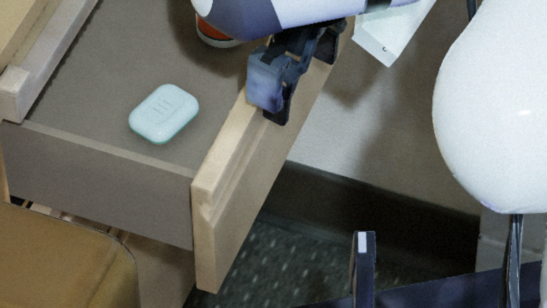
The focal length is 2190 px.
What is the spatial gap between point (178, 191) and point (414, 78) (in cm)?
56.2

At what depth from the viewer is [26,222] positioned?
1.651m

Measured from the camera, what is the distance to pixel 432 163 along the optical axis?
235.7 cm

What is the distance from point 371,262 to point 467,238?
3.013 ft

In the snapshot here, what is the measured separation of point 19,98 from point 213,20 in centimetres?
27.4

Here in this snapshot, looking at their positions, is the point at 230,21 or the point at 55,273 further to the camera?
the point at 55,273

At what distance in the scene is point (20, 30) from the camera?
1743 millimetres

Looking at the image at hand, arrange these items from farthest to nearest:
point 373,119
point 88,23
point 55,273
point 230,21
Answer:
point 373,119
point 88,23
point 55,273
point 230,21

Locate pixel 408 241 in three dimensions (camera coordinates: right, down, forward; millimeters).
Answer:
(151, 99, 2465)

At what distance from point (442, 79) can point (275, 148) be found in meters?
0.739

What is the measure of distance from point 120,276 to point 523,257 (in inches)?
26.87

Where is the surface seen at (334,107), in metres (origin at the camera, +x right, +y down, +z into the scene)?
(0.066, -0.050, 2.351)

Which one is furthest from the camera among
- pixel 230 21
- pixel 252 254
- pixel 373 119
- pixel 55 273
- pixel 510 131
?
pixel 252 254

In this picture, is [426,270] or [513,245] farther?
[426,270]

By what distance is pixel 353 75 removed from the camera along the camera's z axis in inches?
90.65

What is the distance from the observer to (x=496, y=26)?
1106 mm

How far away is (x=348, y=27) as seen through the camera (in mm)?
1984

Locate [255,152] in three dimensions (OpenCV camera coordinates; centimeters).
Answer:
(-1.5, -0.1, 179.5)

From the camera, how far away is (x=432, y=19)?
2.197m

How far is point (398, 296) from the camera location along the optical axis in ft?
5.077

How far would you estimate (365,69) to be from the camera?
2289 mm

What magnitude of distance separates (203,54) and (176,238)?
8.26 inches
